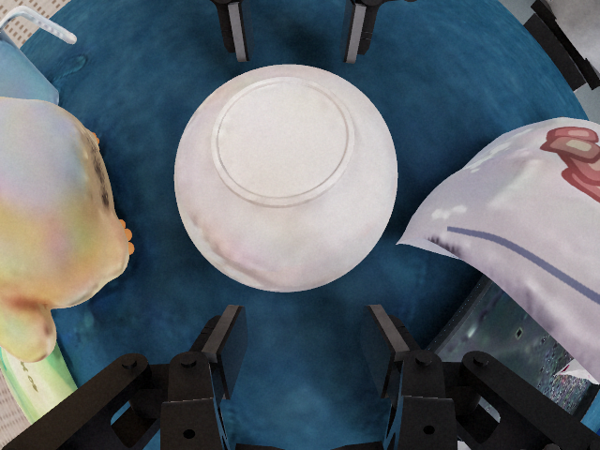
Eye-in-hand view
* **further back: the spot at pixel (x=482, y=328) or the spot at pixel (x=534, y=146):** the spot at pixel (x=482, y=328)
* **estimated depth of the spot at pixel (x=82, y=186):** 88 millimeters
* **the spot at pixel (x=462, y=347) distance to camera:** 128 millimeters
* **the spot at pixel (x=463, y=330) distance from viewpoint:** 130 millimeters
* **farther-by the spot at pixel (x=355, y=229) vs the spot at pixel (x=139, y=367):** 32 millimeters
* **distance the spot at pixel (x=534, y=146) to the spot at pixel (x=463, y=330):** 113 millimeters
